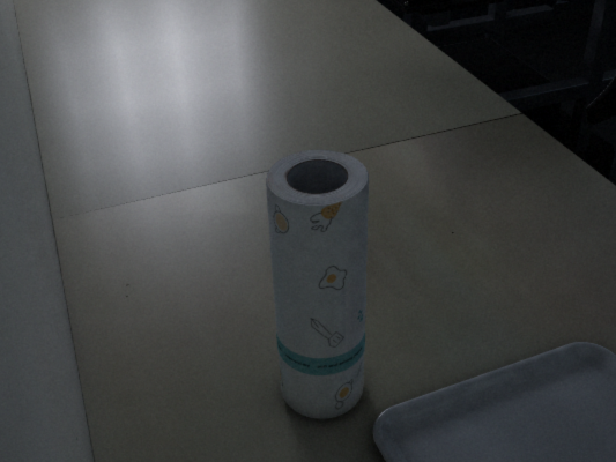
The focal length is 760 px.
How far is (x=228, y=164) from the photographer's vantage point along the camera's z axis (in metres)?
1.071

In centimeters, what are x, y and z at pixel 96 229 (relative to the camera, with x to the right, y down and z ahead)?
(-26.6, -0.2, 95.9)

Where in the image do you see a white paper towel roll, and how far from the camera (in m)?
(314, 338), 0.647 m

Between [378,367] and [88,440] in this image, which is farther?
[378,367]

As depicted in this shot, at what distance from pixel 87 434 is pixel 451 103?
0.768 m

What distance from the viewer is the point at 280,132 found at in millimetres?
1139

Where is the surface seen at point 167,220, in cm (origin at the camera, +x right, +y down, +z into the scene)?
(-17.9, -1.4, 97.0)

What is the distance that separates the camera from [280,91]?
1.244 meters

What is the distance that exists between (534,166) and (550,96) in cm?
86.1

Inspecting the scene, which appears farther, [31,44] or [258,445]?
[31,44]

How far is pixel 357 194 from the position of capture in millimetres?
573

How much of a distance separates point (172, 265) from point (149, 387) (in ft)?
0.614

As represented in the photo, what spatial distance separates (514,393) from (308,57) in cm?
80.0

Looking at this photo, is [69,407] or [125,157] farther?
[125,157]

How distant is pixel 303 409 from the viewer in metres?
0.709

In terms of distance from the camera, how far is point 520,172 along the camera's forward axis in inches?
40.70

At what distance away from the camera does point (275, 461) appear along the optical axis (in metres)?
0.677

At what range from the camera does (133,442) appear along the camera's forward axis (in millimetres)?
697
